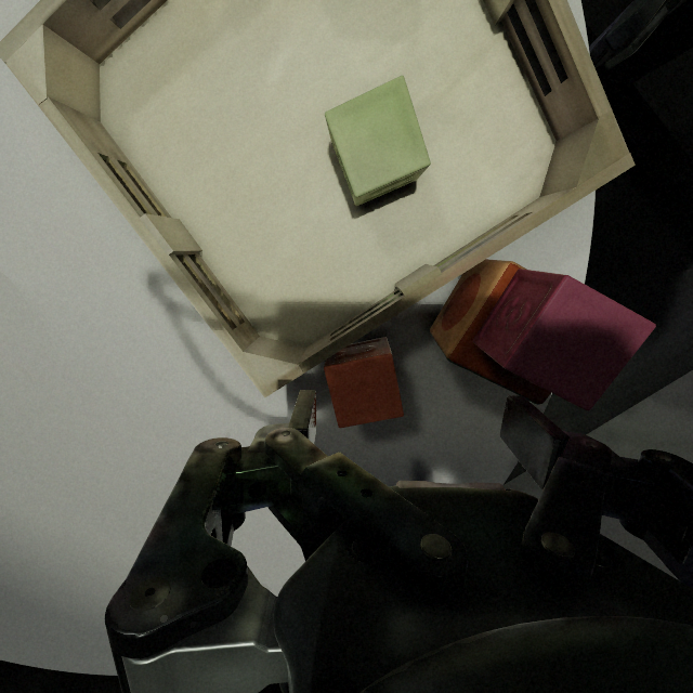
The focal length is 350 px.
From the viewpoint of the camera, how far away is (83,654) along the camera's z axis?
0.437 metres

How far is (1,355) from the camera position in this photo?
1.080 feet

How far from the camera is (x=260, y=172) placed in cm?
27.5

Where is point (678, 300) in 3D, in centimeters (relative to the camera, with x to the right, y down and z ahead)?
(95.8, -13.3, 100.8)

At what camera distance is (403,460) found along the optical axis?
0.347m

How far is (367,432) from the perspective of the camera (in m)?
0.340

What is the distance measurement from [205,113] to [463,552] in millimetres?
321

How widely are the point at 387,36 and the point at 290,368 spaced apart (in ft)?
0.816

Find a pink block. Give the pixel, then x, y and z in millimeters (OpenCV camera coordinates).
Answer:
(588, 337), at (119, -5, 172)

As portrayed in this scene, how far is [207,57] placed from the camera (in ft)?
0.836

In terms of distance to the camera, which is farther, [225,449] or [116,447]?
[116,447]

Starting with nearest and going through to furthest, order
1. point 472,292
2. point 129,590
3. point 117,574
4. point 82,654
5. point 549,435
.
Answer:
point 129,590, point 549,435, point 472,292, point 117,574, point 82,654

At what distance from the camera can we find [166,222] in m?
0.261

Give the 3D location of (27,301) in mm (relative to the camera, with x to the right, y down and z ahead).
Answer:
(-287, -40, 314)

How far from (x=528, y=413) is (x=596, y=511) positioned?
63 millimetres

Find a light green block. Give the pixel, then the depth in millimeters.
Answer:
(383, 125), 217 millimeters

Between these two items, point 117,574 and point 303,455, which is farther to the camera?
point 117,574

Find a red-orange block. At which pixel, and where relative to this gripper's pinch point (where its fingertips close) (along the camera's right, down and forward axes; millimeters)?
(369, 377), offset (-11, -3, 97)

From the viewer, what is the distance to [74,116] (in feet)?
0.780

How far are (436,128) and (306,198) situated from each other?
4.37 inches
